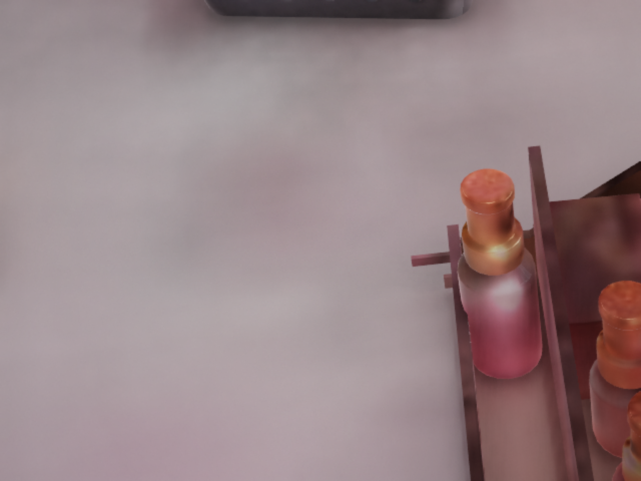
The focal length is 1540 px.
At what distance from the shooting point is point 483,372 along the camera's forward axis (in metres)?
0.393

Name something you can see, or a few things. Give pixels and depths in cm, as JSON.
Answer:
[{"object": "small bottle", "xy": [494, 344], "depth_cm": 38.1}]

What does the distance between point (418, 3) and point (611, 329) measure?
193 mm

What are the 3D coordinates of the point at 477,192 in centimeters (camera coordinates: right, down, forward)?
(3.6, -1.1, 35.4)

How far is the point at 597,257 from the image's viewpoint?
37.7 cm

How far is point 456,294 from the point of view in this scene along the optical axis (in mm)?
385

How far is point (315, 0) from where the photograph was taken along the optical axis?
1.681 feet

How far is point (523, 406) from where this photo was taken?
1.263 feet

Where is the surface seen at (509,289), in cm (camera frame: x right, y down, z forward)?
(4.5, 1.2, 36.8)

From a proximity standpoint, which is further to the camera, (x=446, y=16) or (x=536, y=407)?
(x=446, y=16)

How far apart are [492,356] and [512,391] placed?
0.011m

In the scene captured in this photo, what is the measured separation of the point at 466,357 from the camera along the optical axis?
37.1cm

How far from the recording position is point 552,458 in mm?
373

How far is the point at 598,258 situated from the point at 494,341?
3.3cm

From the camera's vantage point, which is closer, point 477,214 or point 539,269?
point 477,214

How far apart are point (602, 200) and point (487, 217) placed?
4.8 cm

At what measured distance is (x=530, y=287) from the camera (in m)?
0.372

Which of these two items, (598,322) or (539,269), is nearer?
(598,322)
